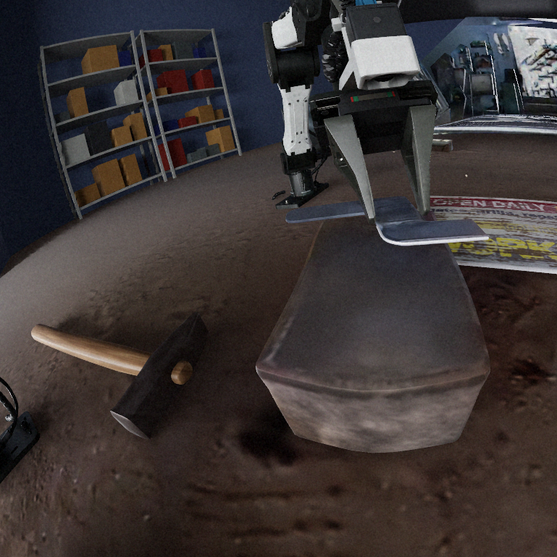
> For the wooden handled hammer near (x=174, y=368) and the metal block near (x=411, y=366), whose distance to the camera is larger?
The wooden handled hammer
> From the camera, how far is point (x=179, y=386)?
0.263 meters
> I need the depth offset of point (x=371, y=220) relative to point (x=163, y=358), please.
-0.060 meters
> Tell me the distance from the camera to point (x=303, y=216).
0.246 meters
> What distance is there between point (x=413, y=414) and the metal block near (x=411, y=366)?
0.031 meters
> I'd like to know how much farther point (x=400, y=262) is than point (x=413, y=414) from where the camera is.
0.079 meters
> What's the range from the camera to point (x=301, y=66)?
0.435 meters
